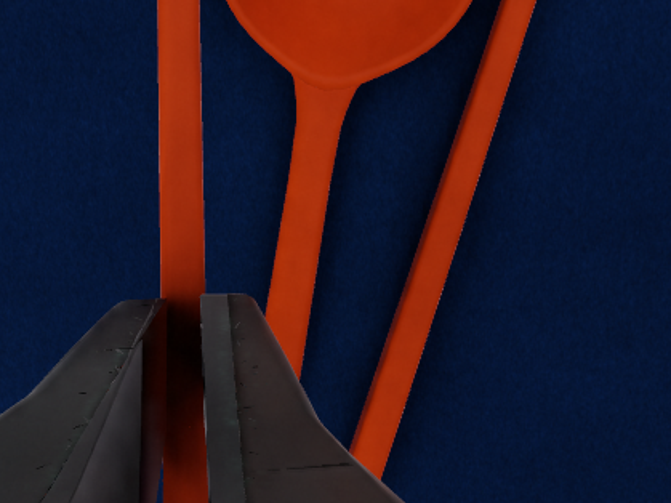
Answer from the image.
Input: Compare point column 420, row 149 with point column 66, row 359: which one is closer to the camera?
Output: That's point column 66, row 359.
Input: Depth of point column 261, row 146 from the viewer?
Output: 222 mm from the camera.
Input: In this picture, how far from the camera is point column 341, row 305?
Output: That's 234 mm.
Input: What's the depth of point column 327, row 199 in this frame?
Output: 219 mm or so.
